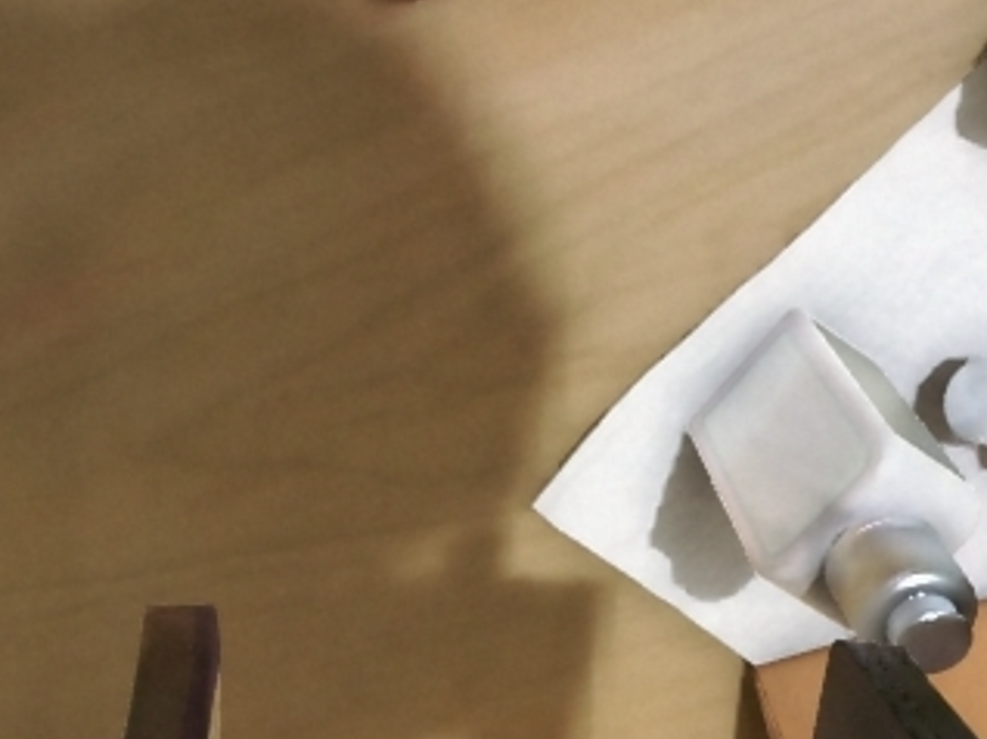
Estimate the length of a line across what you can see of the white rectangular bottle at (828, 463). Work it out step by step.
Actual span ≈ 3.7 cm
Endpoints: (739, 534), (906, 403)
Span in pixels = √((906 − 739)² + (534 − 403)²) = 212 px
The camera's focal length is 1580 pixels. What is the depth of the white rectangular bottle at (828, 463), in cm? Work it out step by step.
Distance = focal length × actual span / span in pixels = 1580 × 3.7 / 212 = 27.6 cm
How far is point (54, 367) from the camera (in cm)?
29.7
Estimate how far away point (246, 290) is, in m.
0.29
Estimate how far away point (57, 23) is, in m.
0.26
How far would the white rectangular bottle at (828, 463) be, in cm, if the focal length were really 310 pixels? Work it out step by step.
Distance = focal length × actual span / span in pixels = 310 × 3.7 / 212 = 5.4 cm
